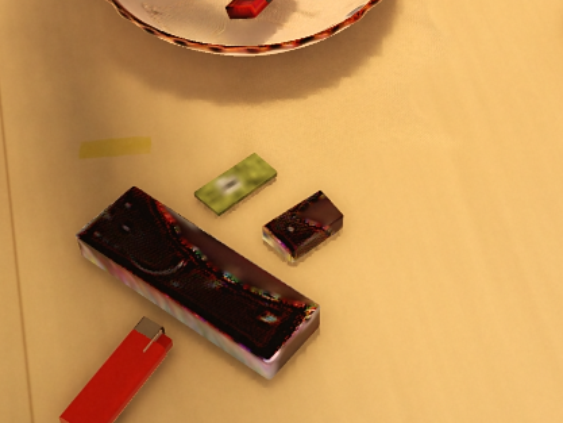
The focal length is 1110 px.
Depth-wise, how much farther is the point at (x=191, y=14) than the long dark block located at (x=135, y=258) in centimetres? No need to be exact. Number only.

13

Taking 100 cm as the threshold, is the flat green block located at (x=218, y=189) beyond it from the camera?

no

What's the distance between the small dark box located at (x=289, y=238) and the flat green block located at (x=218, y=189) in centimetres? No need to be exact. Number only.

7

